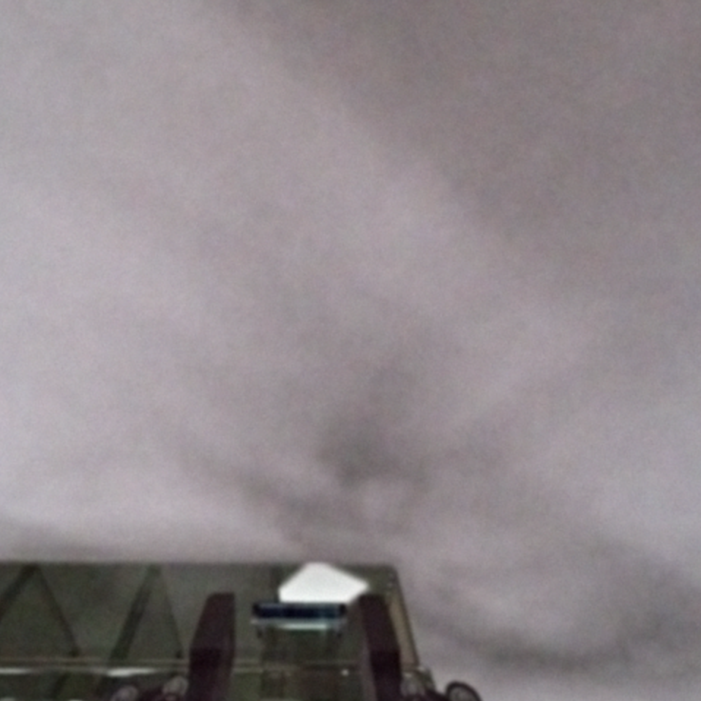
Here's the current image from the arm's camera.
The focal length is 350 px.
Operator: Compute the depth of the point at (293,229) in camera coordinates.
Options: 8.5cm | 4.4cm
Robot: 8.5cm
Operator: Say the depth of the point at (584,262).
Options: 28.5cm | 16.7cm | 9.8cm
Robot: 9.8cm
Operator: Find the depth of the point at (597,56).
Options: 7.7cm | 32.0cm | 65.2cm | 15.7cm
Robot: 7.7cm
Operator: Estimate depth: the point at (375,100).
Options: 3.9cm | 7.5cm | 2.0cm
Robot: 7.5cm
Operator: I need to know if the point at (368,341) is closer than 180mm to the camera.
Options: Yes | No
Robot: Yes
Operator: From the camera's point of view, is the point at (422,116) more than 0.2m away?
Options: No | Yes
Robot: No
